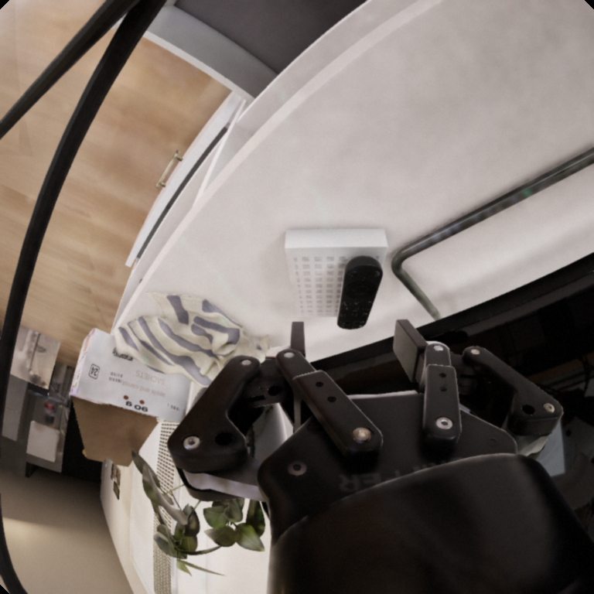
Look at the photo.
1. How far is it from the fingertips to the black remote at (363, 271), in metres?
Close to 0.075 m.
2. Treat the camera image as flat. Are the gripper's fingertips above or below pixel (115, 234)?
In the camera image, the gripper's fingertips are below pixel (115, 234).
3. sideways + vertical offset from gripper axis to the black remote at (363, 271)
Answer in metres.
Move 0.021 m right and 0.022 m up.
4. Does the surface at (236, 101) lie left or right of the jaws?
Left, that's it.
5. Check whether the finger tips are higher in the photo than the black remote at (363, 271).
No.
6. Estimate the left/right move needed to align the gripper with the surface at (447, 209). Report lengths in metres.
I'd say 0.092 m right.
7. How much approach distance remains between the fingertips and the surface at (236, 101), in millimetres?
328 mm more.
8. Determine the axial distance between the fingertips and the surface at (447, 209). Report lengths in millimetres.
Still 67 mm.
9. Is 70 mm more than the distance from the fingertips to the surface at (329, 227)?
No.
